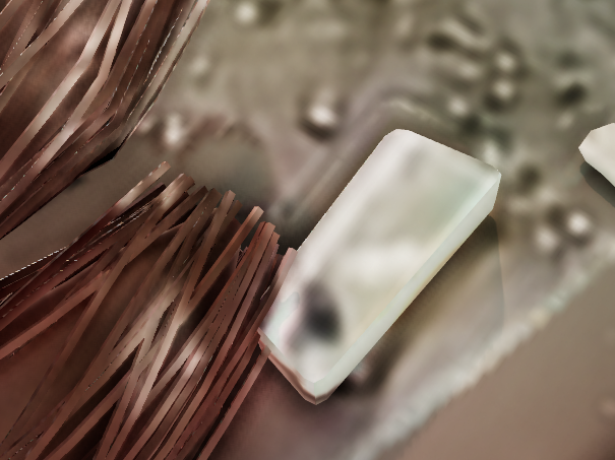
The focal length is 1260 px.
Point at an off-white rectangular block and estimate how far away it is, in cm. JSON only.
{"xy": [404, 218], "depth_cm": 14.7}
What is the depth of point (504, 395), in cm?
14.9
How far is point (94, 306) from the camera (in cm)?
13.1
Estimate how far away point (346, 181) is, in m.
0.160
